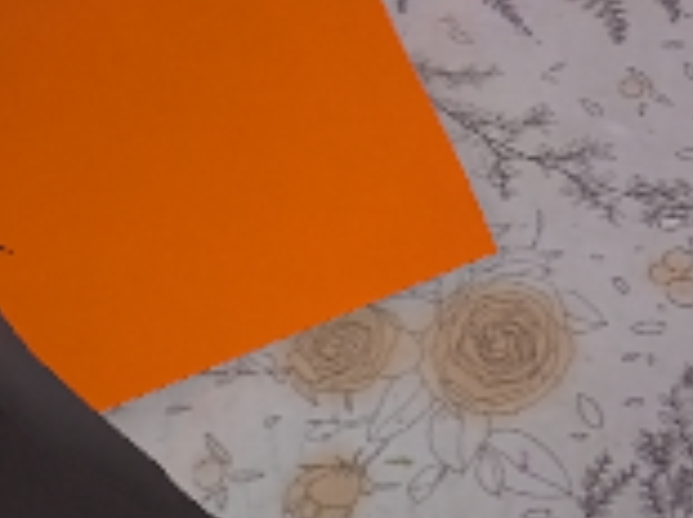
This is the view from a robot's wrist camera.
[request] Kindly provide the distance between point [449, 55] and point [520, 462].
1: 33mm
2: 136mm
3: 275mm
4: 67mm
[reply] 2
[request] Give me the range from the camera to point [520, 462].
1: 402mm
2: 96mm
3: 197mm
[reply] 3
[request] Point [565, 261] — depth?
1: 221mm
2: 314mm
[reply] 1
